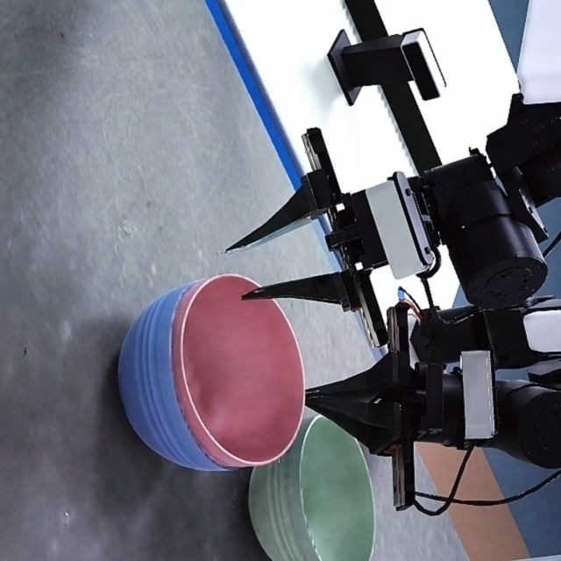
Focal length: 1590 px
Question: I need the actual distance from the red bowl at [216, 390] to the blue bowl at [141, 355], not the on-screen one.
A: 0.12 metres
B: 0.06 metres
Answer: A: 0.12 metres

Question: In this picture, how far from the camera is the red bowl at [216, 390]?
A: 0.12 metres
B: 0.58 metres
C: 1.26 metres
D: 0.26 metres
Answer: C: 1.26 metres

Question: distance from camera to point [10, 352]?
A: 3.81 metres
B: 0.59 metres
C: 2.04 metres
D: 1.09 metres
Answer: D: 1.09 metres

Question: What's the distance from my viewpoint to point [138, 489]?
A: 2.43 metres
B: 1.21 metres
C: 4.90 metres
Answer: B: 1.21 metres

Question: Work out how far the blue bowl at [141, 355] is from the camera's viewpoint.
A: 3.69 metres
B: 2.07 metres
C: 1.16 metres
D: 0.65 metres
Answer: C: 1.16 metres

Question: Please report the distance between the lens and point [185, 488].
A: 0.62 metres
B: 1.27 metres
Answer: B: 1.27 metres

